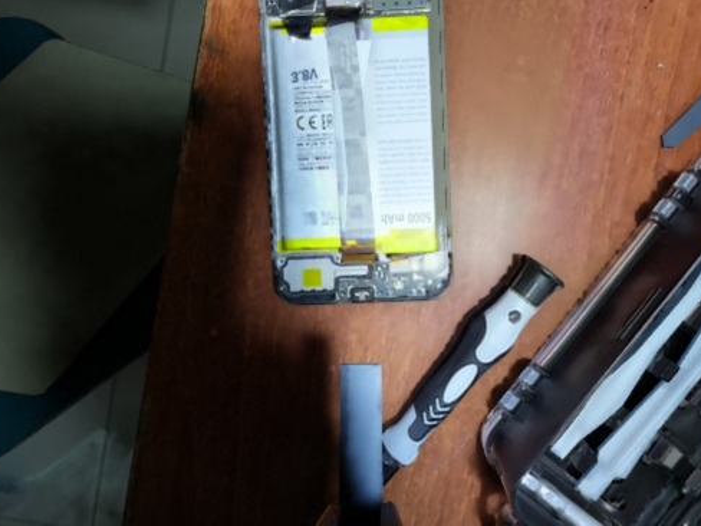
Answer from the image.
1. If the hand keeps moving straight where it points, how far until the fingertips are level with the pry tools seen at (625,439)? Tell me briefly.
It's 1.4 in.
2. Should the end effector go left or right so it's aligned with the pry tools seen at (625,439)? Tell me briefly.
right
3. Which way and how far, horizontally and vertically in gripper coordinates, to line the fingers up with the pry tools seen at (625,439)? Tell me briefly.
The gripper should go 3.4 in right and 1.0 in down.
